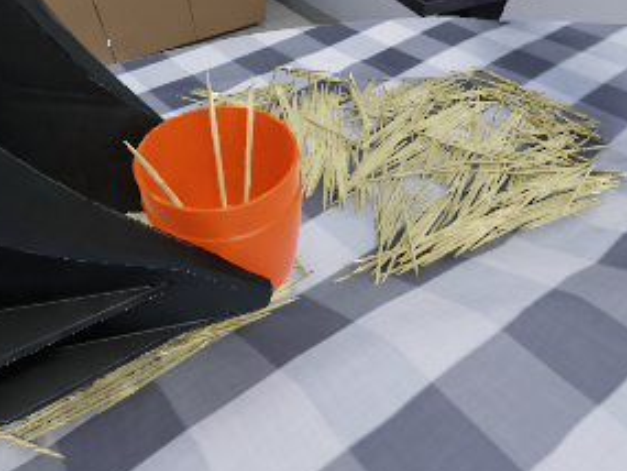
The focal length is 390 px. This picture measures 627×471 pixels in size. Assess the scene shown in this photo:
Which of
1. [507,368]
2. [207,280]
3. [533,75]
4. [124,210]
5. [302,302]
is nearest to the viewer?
[207,280]

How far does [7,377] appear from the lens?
0.089 metres

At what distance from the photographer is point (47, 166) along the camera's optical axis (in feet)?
0.376

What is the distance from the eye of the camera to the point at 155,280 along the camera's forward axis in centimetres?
9.1

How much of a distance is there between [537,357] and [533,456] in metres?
0.037

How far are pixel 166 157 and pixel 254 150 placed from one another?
0.093ft

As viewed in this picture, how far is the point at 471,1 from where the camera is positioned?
428 mm

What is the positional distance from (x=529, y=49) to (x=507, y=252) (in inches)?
9.90

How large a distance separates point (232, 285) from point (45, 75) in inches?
2.88

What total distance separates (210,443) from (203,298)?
0.062m

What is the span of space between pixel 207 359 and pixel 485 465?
112 millimetres

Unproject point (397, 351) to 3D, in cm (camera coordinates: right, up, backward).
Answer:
(3.2, -4.6, -15.8)

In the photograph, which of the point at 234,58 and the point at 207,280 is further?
the point at 234,58

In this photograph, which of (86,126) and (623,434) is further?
(623,434)

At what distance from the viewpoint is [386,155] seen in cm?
27.0

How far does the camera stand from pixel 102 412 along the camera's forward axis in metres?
0.157

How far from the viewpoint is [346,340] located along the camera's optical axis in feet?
0.543

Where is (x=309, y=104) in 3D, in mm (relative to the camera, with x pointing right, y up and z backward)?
(-6, 102, -304)

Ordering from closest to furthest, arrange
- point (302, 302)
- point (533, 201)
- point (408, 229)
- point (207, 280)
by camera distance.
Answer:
point (207, 280) < point (302, 302) < point (408, 229) < point (533, 201)

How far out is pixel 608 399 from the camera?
0.494 feet

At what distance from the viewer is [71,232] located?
6.3cm

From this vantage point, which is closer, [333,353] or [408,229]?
[333,353]

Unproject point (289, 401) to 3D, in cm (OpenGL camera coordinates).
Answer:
(-1.0, -6.1, -14.3)
